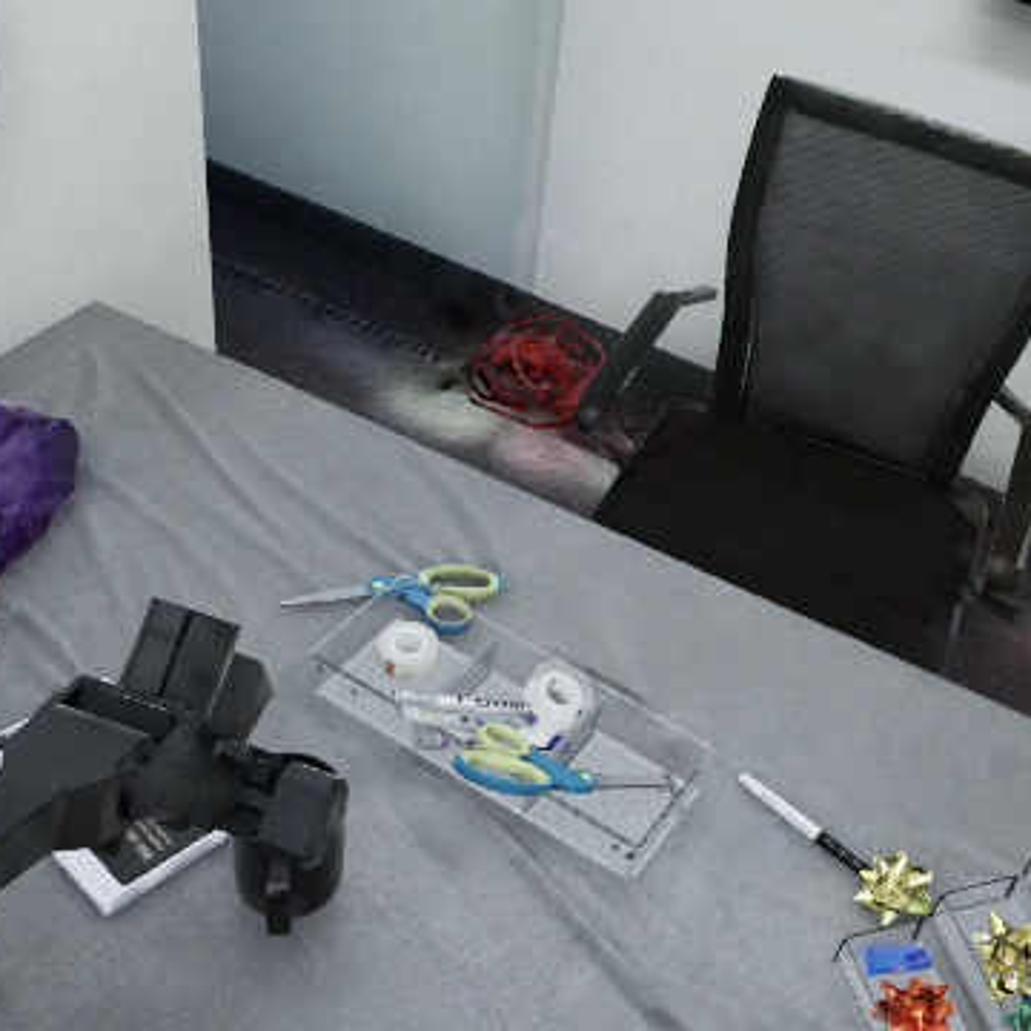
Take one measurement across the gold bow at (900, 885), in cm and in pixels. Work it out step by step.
Real size ~ 6.5 cm
Edge pixels: (856, 895), (933, 878)
Apparent size = sqrt((933 - 856)**2 + (895 - 878)**2) = 79 px
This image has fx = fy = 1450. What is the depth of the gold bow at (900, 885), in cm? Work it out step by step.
Depth = focal length * real size / apparent size = 1450 * 6.5 / 79 = 119.3 cm
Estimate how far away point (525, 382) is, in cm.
276.0
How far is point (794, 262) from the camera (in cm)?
198.9
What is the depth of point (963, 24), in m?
2.254
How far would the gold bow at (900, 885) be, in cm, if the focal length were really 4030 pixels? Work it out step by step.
Depth = focal length * real size / apparent size = 4030 * 6.5 / 79 = 331.6 cm
